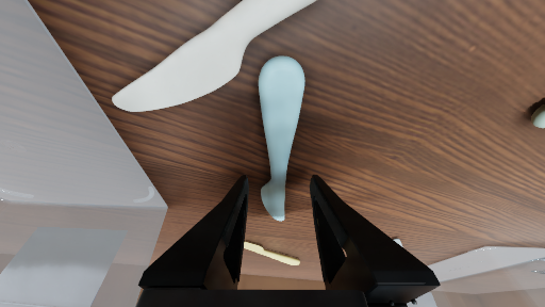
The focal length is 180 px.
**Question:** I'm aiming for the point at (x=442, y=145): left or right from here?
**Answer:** Right.

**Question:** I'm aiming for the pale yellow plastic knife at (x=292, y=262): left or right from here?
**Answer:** Right.

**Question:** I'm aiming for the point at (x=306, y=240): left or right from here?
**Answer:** Right.

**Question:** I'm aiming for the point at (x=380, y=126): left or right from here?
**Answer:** Right.

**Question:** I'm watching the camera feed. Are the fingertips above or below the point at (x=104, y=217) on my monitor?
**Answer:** Above.

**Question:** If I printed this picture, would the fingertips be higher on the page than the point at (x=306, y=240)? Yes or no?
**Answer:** Yes.

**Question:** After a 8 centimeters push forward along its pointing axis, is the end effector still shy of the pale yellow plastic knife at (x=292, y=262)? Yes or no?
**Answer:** No.

